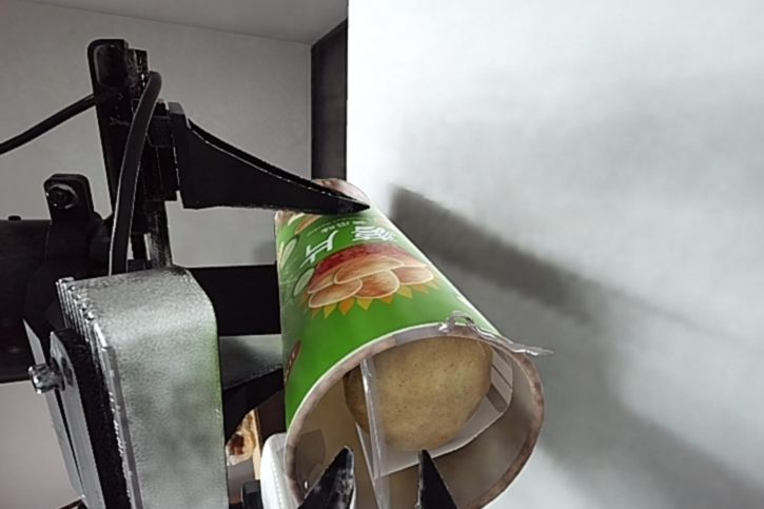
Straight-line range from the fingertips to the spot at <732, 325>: 3.5 inches.
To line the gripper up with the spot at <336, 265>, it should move 0.7 inches to the left and 1.3 inches up.
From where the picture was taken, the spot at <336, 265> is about 5.5 inches away.
